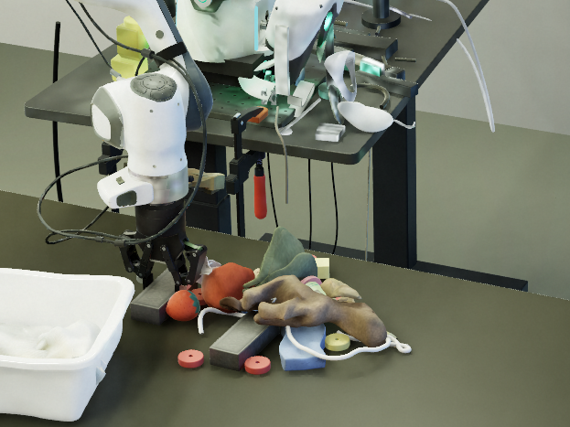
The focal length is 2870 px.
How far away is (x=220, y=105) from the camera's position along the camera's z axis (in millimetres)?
4683

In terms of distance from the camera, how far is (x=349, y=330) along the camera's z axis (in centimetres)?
418.7

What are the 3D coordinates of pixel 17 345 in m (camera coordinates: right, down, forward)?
(-0.382, 0.188, 4.111)

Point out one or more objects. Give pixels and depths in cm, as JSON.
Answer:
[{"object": "brown plush toy", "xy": [299, 304], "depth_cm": 416.9}, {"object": "white rounded controller", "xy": [371, 118], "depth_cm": 460.3}, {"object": "grey block", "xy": [230, 357], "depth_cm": 413.0}]

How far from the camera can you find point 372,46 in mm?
4860

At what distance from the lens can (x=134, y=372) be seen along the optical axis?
4.14 meters

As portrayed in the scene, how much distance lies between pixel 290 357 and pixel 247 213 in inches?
81.63

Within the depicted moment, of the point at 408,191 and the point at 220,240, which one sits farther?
the point at 408,191

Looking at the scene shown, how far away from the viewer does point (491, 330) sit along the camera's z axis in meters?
4.22

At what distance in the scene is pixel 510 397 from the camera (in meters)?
4.05

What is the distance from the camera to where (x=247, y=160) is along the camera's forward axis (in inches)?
181.59

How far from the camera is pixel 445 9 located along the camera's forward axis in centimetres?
504.5

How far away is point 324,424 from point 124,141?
535 millimetres

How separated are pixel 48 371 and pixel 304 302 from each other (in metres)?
0.42

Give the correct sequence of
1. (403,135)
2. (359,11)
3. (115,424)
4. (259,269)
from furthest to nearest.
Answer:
1. (403,135)
2. (359,11)
3. (259,269)
4. (115,424)

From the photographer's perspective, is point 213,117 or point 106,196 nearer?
point 106,196

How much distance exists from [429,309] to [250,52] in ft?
2.18

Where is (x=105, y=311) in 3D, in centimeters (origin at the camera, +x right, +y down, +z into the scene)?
(-26.2, 14.3, 420.1)
